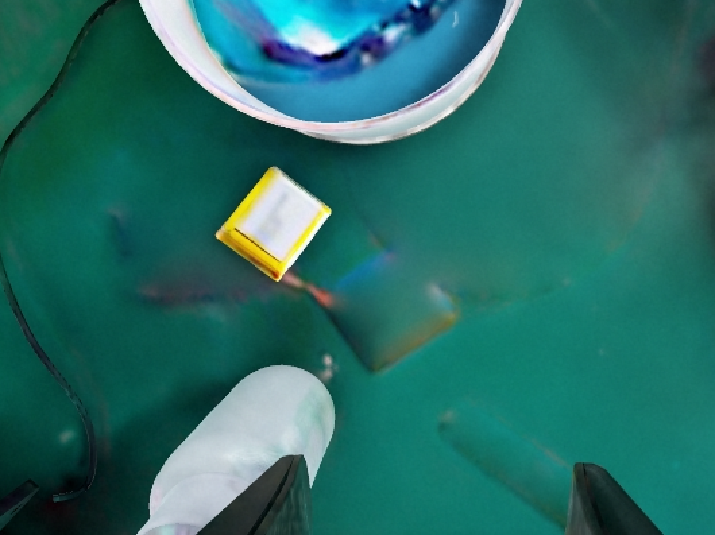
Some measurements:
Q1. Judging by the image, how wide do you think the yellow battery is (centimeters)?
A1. 2.3cm

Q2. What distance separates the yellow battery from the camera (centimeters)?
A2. 21.2cm

